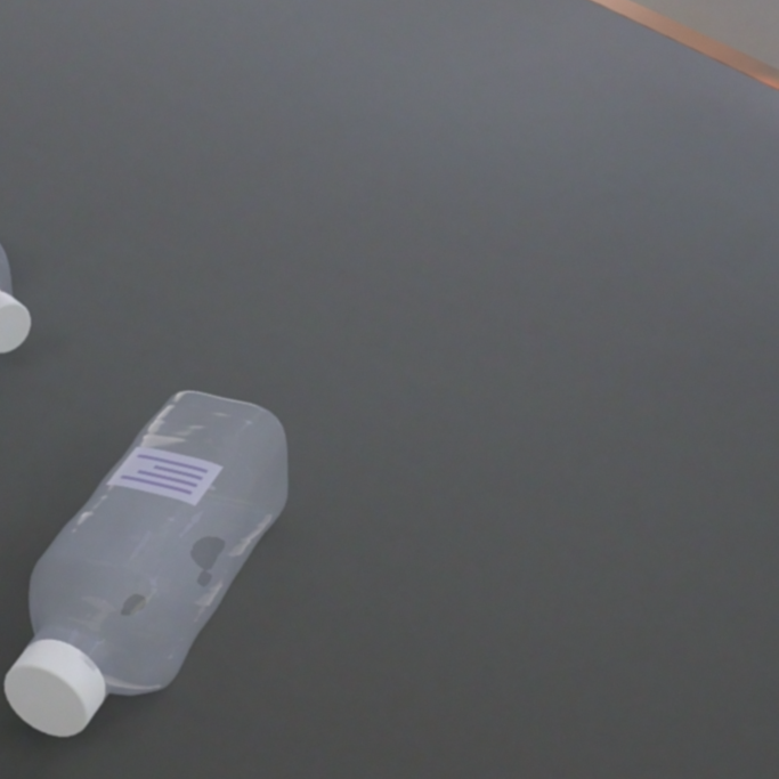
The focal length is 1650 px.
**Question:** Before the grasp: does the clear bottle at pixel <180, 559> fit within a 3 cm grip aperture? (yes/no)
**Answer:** No

